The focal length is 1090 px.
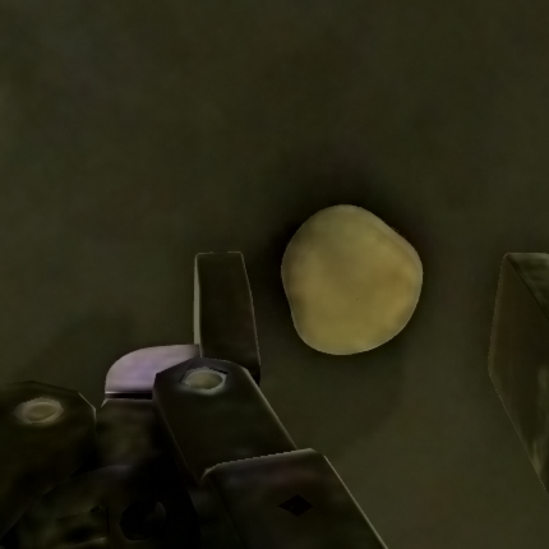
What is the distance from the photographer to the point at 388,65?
6.80 inches

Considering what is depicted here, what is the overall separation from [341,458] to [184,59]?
3.13 inches

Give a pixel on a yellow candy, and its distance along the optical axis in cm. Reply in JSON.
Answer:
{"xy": [335, 257], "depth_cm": 17.4}

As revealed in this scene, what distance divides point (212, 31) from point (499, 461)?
0.096 meters

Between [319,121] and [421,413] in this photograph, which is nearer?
[319,121]

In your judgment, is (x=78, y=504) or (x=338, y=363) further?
(x=338, y=363)

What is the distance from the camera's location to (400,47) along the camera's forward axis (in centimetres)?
17.2

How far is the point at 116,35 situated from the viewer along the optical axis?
16.8 cm

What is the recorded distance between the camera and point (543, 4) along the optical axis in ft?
0.559

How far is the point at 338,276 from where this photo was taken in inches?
6.89

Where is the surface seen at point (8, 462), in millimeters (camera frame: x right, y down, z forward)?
(-27, 19, 108)

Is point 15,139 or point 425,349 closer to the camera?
point 15,139

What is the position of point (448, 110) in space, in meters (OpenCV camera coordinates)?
(0.028, -0.026, 0.176)

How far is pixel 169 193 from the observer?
17.9cm

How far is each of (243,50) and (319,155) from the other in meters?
0.021

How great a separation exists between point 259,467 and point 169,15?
0.088 m

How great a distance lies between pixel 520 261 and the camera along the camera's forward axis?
0.542 ft

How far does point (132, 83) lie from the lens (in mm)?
171
